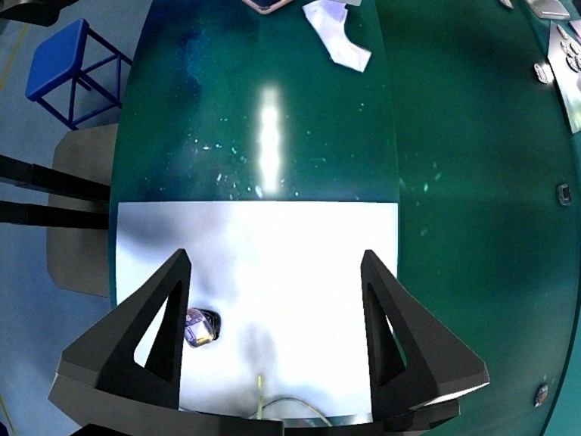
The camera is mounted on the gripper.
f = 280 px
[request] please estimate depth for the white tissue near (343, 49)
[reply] 30.7 centimeters.
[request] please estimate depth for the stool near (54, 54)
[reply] 60.9 centimeters.
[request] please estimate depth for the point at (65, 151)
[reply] 79.7 centimeters.
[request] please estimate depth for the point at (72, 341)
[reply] 98.1 centimeters.
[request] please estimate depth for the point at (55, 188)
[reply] 52.6 centimeters.
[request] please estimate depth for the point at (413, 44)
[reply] 31.8 centimeters.
